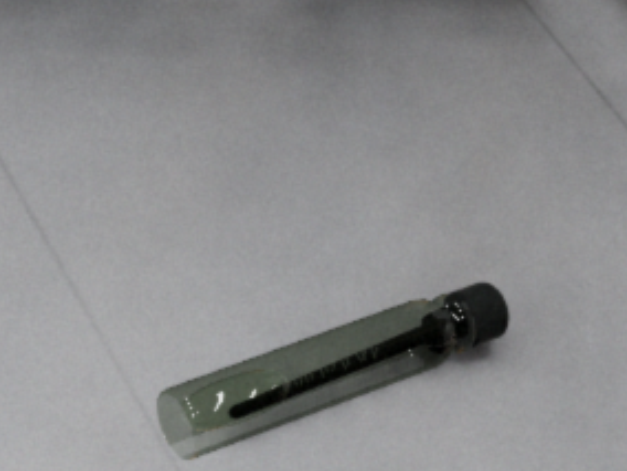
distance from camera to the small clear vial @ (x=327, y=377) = 0.373m
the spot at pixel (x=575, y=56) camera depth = 0.449m
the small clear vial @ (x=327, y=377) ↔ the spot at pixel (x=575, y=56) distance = 0.097m
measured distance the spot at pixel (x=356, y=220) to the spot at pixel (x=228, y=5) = 0.054m
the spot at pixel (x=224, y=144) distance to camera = 0.422m
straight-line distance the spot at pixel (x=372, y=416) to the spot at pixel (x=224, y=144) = 0.060m
